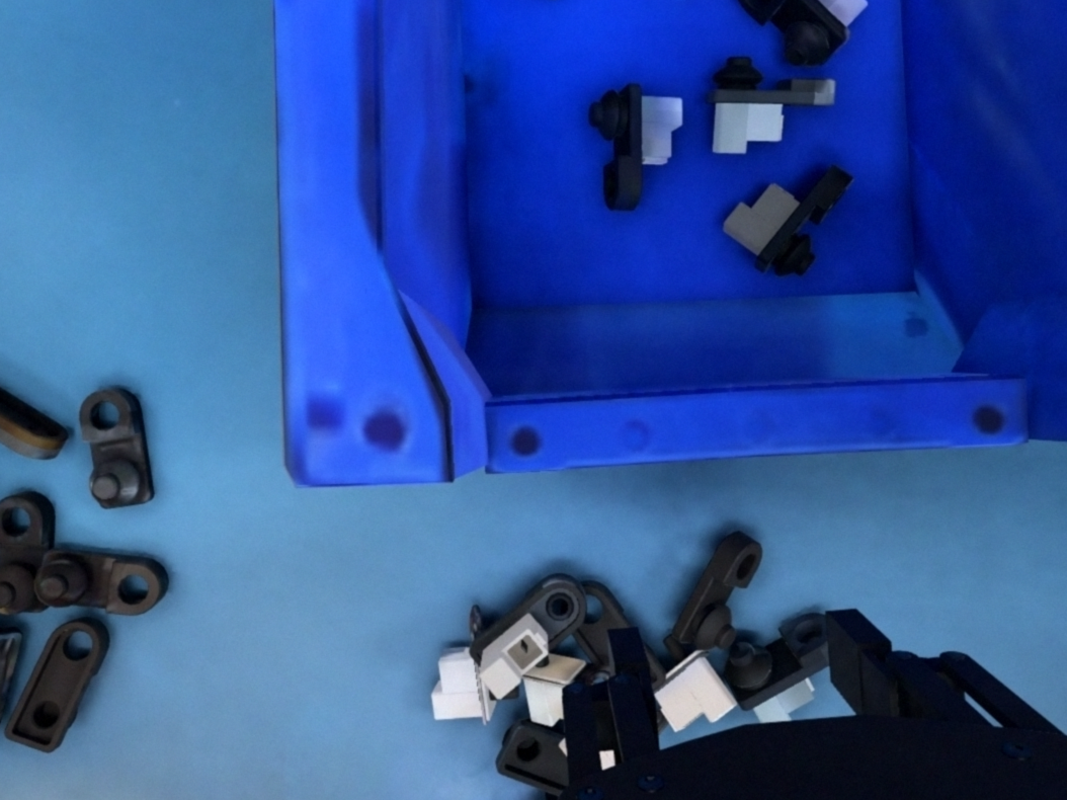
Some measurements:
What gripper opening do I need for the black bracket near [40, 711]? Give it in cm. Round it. 2 cm
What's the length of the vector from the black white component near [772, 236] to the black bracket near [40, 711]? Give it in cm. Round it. 33 cm
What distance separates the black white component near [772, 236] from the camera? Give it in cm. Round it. 29 cm
